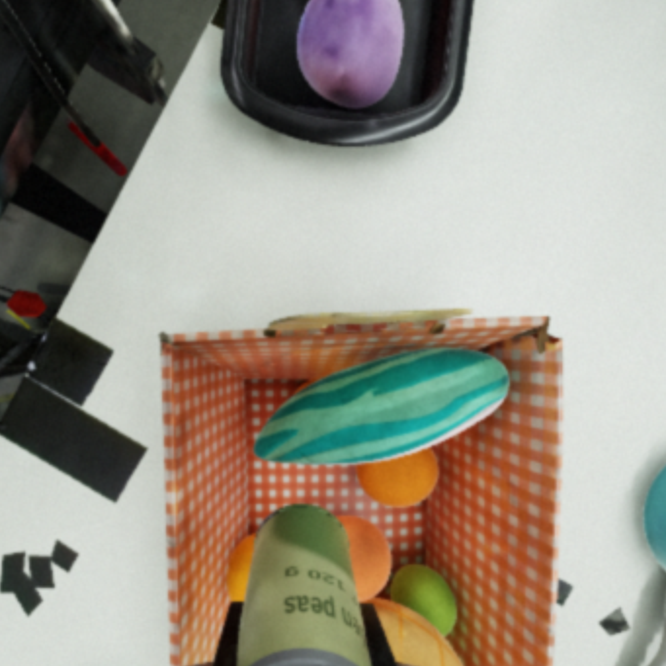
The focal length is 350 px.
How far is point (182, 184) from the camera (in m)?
0.25
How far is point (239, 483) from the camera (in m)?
0.24
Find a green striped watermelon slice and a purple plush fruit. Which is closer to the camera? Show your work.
Green striped watermelon slice: pixel (358, 409), depth ≈ 15.2 cm
Purple plush fruit: pixel (340, 16), depth ≈ 18.0 cm
Comparison: 15.2 < 18.0
Answer: green striped watermelon slice
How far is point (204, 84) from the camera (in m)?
0.25
